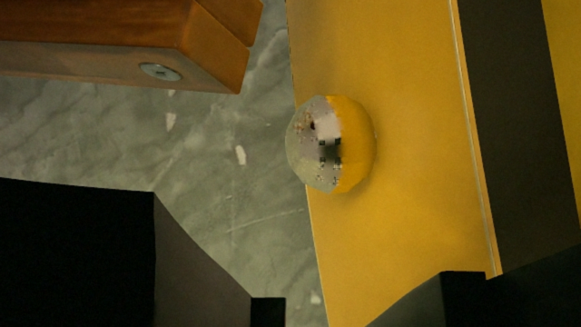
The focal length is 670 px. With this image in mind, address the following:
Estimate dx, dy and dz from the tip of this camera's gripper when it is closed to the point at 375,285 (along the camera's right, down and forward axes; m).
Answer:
(0.015, 0.011, 0.072)

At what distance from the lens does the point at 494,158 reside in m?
0.107

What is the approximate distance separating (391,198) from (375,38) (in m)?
0.032

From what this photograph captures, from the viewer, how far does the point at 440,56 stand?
0.371 feet

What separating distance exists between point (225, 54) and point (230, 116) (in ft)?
0.547

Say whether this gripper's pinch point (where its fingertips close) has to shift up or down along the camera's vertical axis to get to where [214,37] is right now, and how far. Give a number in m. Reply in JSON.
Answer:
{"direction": "up", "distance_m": 0.036}

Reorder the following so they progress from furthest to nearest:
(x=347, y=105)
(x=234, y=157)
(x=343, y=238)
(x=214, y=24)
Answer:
1. (x=234, y=157)
2. (x=343, y=238)
3. (x=347, y=105)
4. (x=214, y=24)

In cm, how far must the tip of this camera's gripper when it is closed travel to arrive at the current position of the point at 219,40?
5.3

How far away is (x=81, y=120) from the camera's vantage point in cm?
26.0

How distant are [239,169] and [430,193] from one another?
0.536 ft

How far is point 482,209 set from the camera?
4.18 inches

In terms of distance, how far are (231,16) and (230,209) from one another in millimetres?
168

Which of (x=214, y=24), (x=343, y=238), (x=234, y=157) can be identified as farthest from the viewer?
(x=234, y=157)

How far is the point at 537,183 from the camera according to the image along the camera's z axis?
10.9cm

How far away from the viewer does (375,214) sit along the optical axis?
0.141 metres

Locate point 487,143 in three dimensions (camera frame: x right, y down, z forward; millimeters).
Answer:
(32, -3, 107)

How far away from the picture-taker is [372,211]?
0.143 meters

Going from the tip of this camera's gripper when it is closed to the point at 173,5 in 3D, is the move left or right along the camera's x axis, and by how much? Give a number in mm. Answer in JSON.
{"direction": "left", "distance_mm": 22}

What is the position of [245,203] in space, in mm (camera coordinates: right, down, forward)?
(-19, 17, 276)

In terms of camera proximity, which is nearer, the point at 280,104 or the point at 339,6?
the point at 339,6

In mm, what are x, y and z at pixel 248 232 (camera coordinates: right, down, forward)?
(-17, 28, 274)

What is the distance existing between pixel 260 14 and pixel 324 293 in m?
0.088

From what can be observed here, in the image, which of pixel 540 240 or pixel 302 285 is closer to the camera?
pixel 540 240

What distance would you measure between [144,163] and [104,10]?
0.161 m

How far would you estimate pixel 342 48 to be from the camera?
14.9 centimetres

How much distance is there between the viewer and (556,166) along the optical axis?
11.1cm

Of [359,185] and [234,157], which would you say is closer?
[359,185]
